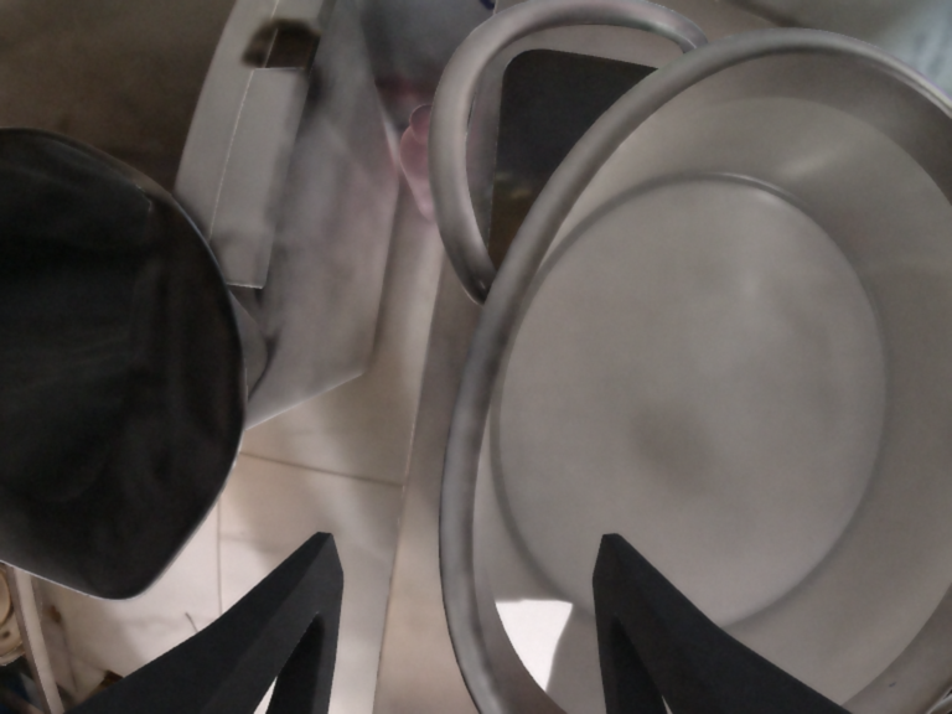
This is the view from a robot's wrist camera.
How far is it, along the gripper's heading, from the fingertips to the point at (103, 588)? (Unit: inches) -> 1.0
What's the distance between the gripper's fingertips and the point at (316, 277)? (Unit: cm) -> 28.8
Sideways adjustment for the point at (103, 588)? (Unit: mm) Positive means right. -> -145
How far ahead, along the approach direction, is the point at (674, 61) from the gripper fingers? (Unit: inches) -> 2.3
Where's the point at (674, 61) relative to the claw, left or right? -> right
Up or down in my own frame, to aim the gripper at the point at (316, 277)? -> down
